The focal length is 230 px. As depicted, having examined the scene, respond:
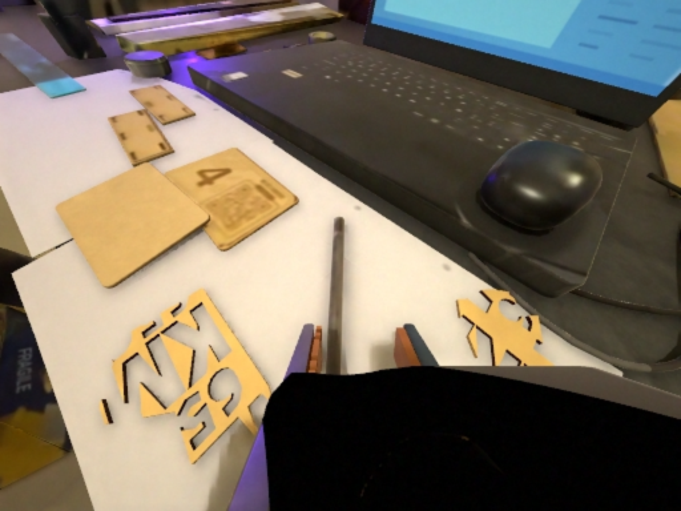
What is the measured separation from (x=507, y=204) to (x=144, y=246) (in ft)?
0.756

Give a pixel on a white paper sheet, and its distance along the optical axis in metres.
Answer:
(83, 148), 0.211 metres

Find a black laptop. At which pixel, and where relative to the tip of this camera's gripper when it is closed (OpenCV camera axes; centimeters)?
(414, 131), offset (6.3, -15.2, 12.4)

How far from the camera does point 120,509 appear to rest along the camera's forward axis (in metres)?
0.086

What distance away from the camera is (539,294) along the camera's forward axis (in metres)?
0.146

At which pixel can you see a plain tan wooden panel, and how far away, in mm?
[111, 224], 158 mm

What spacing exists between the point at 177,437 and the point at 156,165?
210mm

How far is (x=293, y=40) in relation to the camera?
42.4 cm

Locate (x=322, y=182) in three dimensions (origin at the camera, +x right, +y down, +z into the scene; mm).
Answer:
(-16, -63, 197)

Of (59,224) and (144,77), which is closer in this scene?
(59,224)

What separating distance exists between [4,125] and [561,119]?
57.0 cm

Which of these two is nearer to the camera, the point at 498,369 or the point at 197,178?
the point at 498,369

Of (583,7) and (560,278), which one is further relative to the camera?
(583,7)

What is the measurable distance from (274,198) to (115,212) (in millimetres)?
112

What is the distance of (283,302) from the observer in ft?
0.442

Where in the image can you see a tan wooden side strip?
(150, 99)

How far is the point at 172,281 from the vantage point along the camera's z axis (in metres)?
0.140

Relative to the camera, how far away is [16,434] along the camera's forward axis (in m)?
0.594

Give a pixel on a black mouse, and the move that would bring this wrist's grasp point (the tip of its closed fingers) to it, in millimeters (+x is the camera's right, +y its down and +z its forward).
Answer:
(563, 172), offset (119, -82, 38)

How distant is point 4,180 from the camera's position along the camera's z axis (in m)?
0.183

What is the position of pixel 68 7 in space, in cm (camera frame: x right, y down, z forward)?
(-35.3, -32.2, 29.5)

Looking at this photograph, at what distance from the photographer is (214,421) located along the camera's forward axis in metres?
0.100
